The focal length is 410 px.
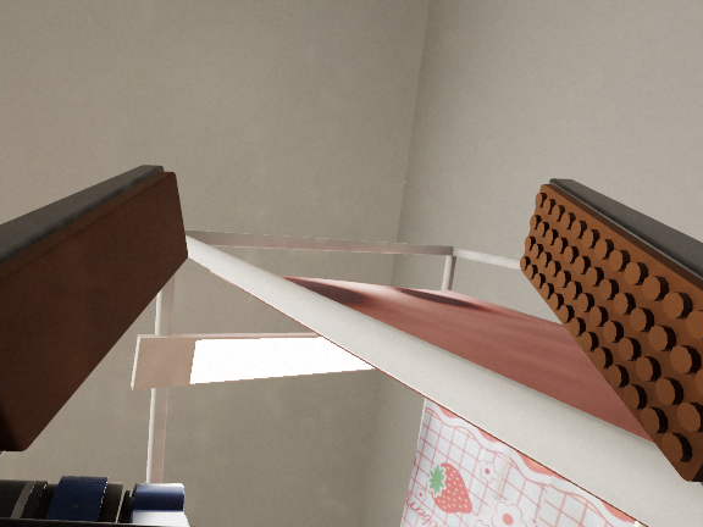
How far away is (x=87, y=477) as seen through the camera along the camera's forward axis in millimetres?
387

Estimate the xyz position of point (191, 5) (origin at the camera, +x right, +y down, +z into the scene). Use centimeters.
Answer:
(-63.1, -101.0, 159.6)

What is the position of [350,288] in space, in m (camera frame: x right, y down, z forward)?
(-0.002, 0.048, 0.779)

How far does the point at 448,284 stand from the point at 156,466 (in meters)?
0.77

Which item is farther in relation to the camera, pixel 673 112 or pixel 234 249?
pixel 234 249

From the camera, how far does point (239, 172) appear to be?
1832 millimetres

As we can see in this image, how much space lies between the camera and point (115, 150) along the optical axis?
1.53 metres

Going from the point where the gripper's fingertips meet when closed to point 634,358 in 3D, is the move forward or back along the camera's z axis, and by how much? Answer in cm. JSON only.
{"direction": "back", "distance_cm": 4.6}

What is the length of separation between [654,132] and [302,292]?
166.2 cm

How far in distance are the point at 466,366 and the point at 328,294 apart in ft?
1.59

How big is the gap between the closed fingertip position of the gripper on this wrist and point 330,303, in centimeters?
19.4

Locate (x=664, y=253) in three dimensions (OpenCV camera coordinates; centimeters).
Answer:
(4.1, -0.1, 5.5)

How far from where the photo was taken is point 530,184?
71.85 inches

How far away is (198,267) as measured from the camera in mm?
1796

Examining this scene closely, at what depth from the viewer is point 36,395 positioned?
0.159ft

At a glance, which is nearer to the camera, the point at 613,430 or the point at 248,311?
the point at 613,430

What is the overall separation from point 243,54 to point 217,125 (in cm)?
32.4

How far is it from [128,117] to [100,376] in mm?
1027

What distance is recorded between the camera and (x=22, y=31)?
1.31 m

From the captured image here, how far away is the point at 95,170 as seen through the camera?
1502 millimetres

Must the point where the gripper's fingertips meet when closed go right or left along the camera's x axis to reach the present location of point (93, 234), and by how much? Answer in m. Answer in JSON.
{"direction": "left", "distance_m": 0.038}

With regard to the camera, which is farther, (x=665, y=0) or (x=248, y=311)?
(x=248, y=311)

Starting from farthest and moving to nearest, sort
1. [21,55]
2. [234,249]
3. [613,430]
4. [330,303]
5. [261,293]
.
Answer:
[234,249], [21,55], [261,293], [330,303], [613,430]

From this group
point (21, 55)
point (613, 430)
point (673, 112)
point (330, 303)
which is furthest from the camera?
point (673, 112)

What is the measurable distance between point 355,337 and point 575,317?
0.619 feet

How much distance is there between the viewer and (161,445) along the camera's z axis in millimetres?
703

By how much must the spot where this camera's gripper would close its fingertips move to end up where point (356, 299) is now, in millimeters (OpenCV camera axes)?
(8, 74, 569)
